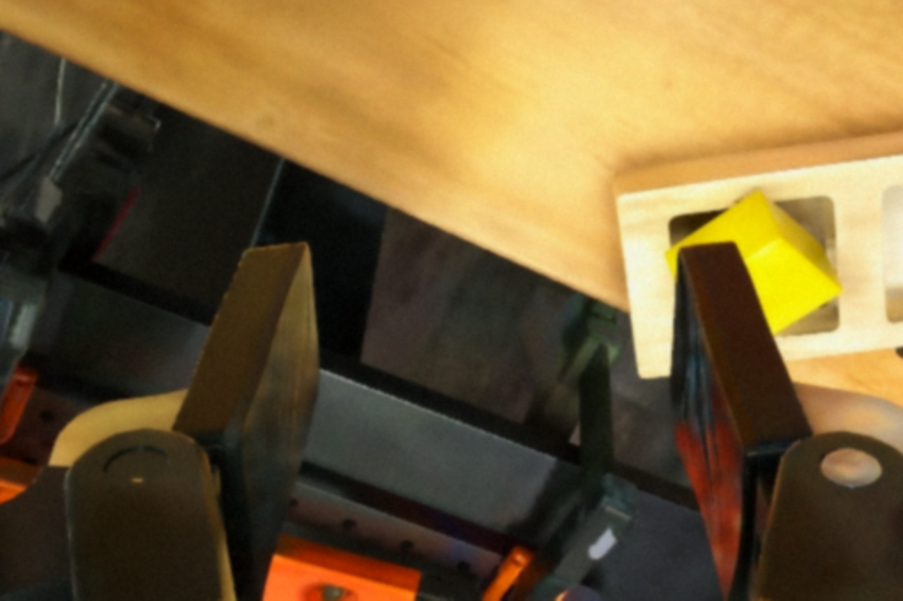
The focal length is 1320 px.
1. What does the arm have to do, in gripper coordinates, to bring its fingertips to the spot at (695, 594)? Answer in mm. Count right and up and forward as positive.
(+88, -326, +287)
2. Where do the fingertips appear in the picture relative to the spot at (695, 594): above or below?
above
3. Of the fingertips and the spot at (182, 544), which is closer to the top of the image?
the fingertips
